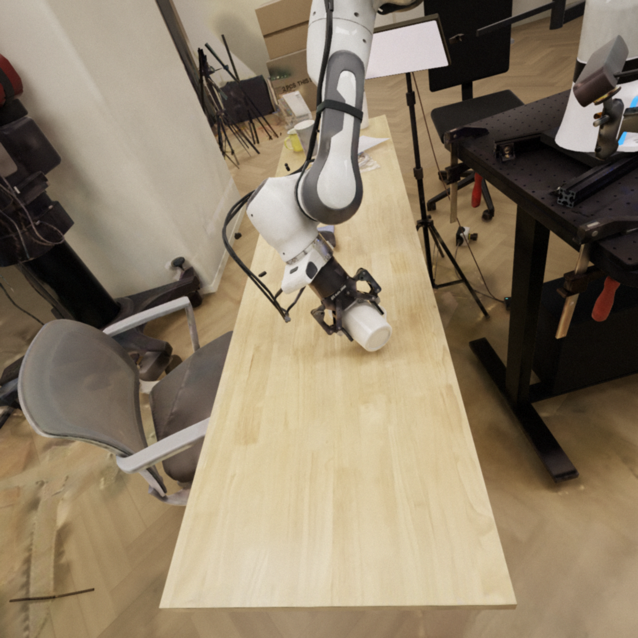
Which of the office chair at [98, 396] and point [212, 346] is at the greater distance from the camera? point [212, 346]
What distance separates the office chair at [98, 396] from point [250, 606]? approximately 681 millimeters
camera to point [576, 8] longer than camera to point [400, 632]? no
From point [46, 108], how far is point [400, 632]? approximately 2366 millimeters
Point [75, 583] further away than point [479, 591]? yes
